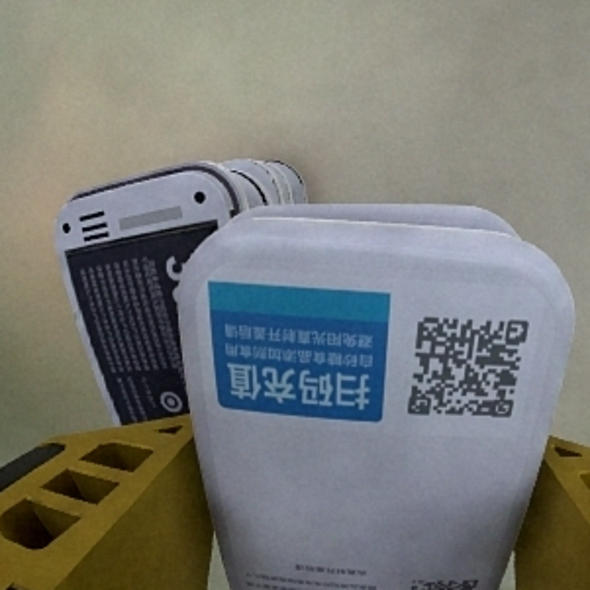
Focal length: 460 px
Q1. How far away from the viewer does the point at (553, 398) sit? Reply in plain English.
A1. Its depth is about 2.3 inches.

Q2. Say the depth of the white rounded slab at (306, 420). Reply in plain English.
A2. I'd say 2.6 inches.

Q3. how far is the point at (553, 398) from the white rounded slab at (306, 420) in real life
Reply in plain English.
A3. ~1.5 inches

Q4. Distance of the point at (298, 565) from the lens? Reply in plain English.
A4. I'd estimate 3.1 inches.

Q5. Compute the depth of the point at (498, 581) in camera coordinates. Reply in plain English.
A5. It's 2.9 inches away.

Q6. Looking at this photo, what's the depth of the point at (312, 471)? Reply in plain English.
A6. It's roughly 2.8 inches from the lens.

